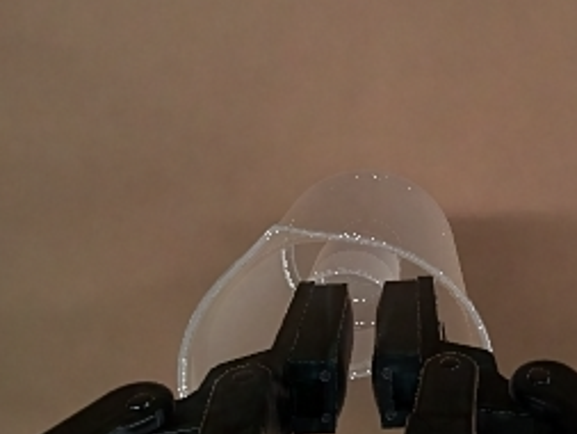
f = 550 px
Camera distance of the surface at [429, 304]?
5.9 inches or so.

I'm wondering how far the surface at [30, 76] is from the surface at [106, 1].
My estimate is 1.6 inches.

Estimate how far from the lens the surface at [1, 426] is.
Looks like 11.3 inches.

